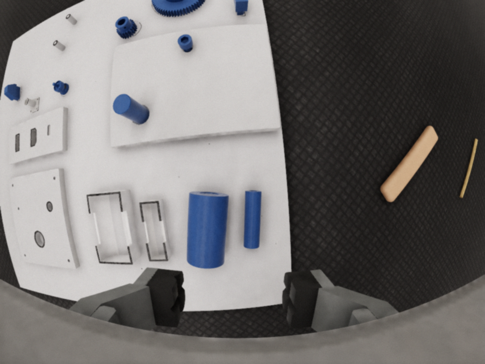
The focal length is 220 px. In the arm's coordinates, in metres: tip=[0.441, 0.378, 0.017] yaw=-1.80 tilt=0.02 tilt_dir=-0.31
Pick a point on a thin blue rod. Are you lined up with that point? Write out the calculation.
Thin blue rod: pixel (250, 219)
Going straight down, the gripper lands at: (233, 224)
Gap right in the image ≈ 0.013 m
Gap up in the image ≈ 0.008 m
Image right, in the arm's axes = (cos(yaw), sin(yaw)) = (cos(-1.80), sin(-1.80)) = (-0.227, -0.974)
Image up, in the arm's axes = (-sin(yaw), cos(yaw)) = (0.974, -0.227)
Move = gap right * image right + gap up * image up = 0.013 * (-0.227, -0.974) + 0.008 * (0.974, -0.227) = (0.005, -0.014) m
Goal = tip + move = (0.441, 0.378) + (0.005, -0.014) = (0.446, 0.364) m
Length of the move = sqrt(0.005^2 + (-0.014)^2) = 0.015 m
Lined up (within 0.02 m)? 0.015 < 0.02, so yes
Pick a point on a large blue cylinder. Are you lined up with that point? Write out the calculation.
Large blue cylinder: pixel (209, 212)
Going straight down, the gripper lands at: (233, 224)
Gap right in the image ≈ -0.018 m
Gap up in the image ≈ 0.017 m
Image right, in the arm's axes = (cos(yaw), sin(yaw)) = (cos(-1.80), sin(-1.80)) = (-0.227, -0.974)
Image up, in the arm's axes = (-sin(yaw), cos(yaw)) = (0.974, -0.227)
Move = gap right * image right + gap up * image up = -0.018 * (-0.227, -0.974) + 0.017 * (0.974, -0.227) = (0.021, 0.014) m
Goal = tip + move = (0.441, 0.378) + (0.021, 0.014) = (0.462, 0.392) m
Length of the move = sqrt(0.021^2 + 0.014^2) = 0.025 m
Lined up (within 0.02 m)? 0.025 >= 0.02, so no
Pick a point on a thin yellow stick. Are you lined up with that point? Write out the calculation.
Thin yellow stick: pixel (463, 189)
Going straight down, the gripper lands at: (233, 224)
Gap right in the image ≈ 0.321 m
Gap up in the image ≈ 0.034 m
Image right, in the arm's axes = (cos(yaw), sin(yaw)) = (cos(-1.80), sin(-1.80)) = (-0.227, -0.974)
Image up, in the arm's axes = (-sin(yaw), cos(yaw)) = (0.974, -0.227)
Move = gap right * image right + gap up * image up = 0.321 * (-0.227, -0.974) + 0.034 * (0.974, -0.227) = (-0.040, -0.320) m
Goal = tip + move = (0.441, 0.378) + (-0.040, -0.320) = (0.401, 0.058) m
Length of the move = sqrt((-0.040)^2 + (-0.320)^2) = 0.322 m
Lined up (within 0.02 m)? 0.322 >= 0.02, so no
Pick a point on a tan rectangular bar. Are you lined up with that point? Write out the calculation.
Tan rectangular bar: pixel (415, 160)
Going straight down, the gripper lands at: (233, 224)
Gap right in the image ≈ 0.195 m
Gap up in the image ≈ 0.065 m
Image right, in the arm's axes = (cos(yaw), sin(yaw)) = (cos(-1.80), sin(-1.80)) = (-0.227, -0.974)
Image up, in the arm's axes = (-sin(yaw), cos(yaw)) = (0.974, -0.227)
Move = gap right * image right + gap up * image up = 0.195 * (-0.227, -0.974) + 0.065 * (0.974, -0.227) = (0.019, -0.205) m
Goal = tip + move = (0.441, 0.378) + (0.019, -0.205) = (0.460, 0.173) m
Length of the move = sqrt(0.019^2 + (-0.205)^2) = 0.206 m
Lined up (within 0.02 m)? 0.206 >= 0.02, so no
